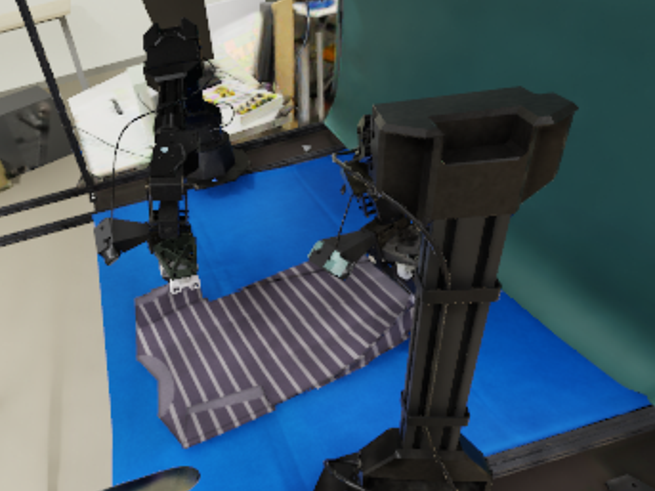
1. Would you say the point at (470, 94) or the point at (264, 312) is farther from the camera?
The point at (264, 312)
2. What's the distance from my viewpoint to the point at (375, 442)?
42.0 cm
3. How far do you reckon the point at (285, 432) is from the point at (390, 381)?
17.5 cm
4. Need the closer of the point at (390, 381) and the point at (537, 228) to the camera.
The point at (390, 381)
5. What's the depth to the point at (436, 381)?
36.1 cm
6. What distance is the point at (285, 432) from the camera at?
63.2 cm
